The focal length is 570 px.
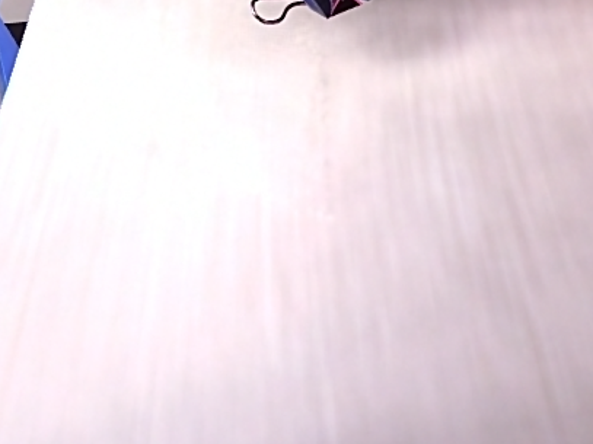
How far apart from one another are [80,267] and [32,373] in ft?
0.08

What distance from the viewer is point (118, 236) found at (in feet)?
0.44

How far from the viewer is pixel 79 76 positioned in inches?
6.21

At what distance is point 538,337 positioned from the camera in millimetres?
117

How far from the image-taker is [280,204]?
0.441 ft

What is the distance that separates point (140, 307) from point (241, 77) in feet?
0.22

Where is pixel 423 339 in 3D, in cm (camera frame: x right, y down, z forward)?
(2.5, 2.3, 11.9)

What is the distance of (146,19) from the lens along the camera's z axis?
0.17 m

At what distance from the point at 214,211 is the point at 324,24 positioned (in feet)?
0.21

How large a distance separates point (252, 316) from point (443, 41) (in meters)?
0.09

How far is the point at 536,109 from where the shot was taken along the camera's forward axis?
0.457 ft

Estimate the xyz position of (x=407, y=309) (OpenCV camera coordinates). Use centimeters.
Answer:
(2.3, 1.7, 12.1)

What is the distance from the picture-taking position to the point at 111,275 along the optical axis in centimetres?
13.1

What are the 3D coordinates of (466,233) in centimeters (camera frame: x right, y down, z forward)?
(3.7, 0.2, 12.7)

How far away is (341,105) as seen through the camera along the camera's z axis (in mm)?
145

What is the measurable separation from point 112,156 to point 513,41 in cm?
11.0

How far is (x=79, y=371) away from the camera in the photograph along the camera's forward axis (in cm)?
12.2
